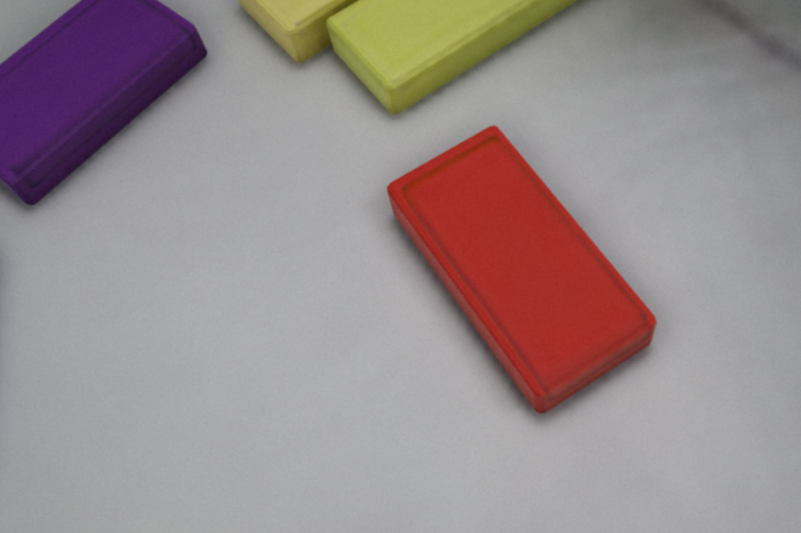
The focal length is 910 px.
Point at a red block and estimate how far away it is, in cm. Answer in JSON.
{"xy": [584, 322], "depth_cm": 18.8}
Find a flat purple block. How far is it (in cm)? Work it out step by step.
Location: (67, 72)
Edges: (34, 38), (116, 133)
Apparent span = sqrt((116 - 34)**2 + (133 - 38)**2) = 125 px
Actual span ~ 3.3 cm
Depth = focal length * actual span / apparent span = 910 * 3.3 / 125 = 24.0 cm
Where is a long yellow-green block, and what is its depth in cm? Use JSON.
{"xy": [397, 34], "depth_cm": 22.7}
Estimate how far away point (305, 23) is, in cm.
23.0
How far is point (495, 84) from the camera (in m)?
0.233
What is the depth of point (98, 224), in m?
0.221
